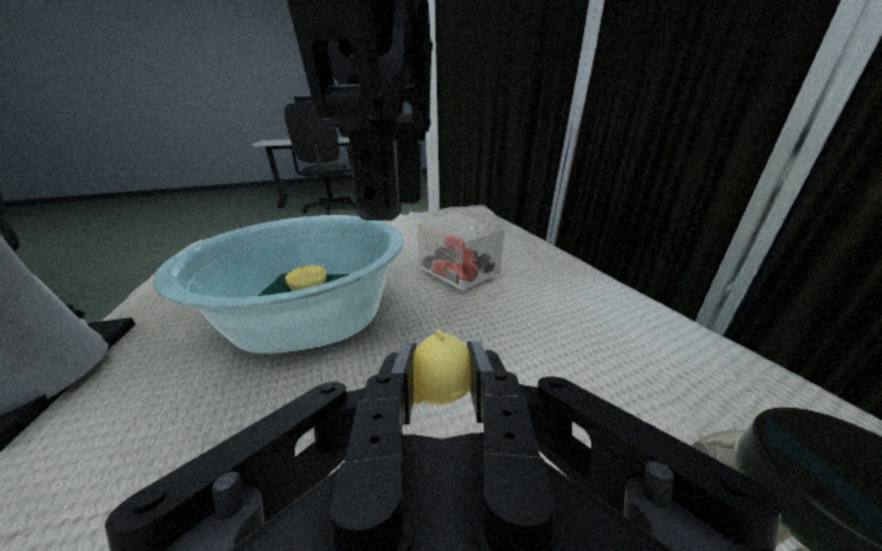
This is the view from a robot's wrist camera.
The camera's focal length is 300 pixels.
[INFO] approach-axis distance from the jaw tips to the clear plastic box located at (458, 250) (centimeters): 26.9
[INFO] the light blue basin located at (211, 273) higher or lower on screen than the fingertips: higher
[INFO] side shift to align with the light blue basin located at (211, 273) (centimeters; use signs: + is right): -28.2
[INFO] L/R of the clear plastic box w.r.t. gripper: right
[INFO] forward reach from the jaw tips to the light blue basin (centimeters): 22.2
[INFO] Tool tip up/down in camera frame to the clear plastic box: up
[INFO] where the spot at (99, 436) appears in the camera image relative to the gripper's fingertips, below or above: below
